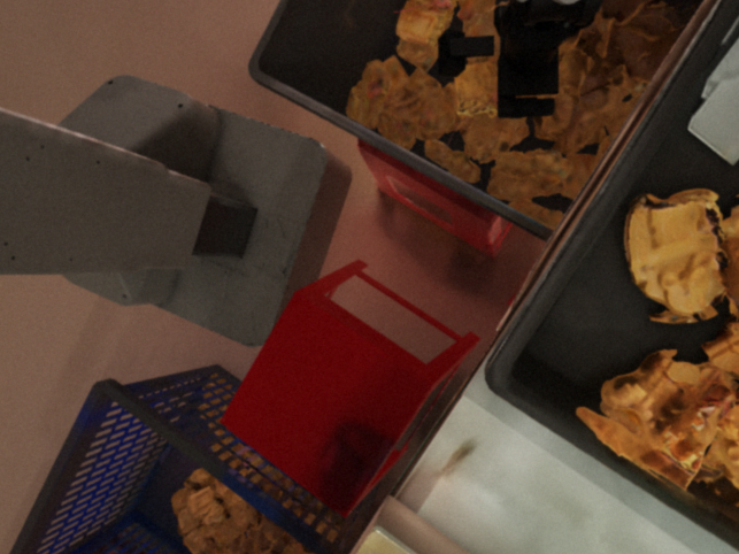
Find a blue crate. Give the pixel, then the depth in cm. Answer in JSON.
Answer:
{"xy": [153, 498], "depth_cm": 142.7}

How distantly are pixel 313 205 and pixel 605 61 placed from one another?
0.623 metres

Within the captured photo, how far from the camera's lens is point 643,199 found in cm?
38.9

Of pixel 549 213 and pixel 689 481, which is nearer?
pixel 689 481

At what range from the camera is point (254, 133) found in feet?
3.491

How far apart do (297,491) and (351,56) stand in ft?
3.605

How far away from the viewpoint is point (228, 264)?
1089 mm

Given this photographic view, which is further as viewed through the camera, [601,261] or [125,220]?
[125,220]

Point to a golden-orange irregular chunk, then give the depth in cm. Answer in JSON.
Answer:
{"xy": [672, 441], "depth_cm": 33.7}

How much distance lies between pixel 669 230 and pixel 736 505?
0.743ft

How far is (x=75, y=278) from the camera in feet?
3.474

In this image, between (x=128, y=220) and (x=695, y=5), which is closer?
(x=695, y=5)

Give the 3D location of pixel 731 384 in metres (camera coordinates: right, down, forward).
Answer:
(0.297, 0.088, 0.358)

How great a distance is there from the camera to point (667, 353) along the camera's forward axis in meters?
0.391

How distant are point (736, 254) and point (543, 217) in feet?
1.062

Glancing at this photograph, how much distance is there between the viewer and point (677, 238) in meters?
0.374

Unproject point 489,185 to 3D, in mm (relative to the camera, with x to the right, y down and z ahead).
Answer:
(194, -148, 733)

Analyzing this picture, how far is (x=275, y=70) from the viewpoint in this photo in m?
0.608

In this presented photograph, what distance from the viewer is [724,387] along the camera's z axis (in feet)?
1.130
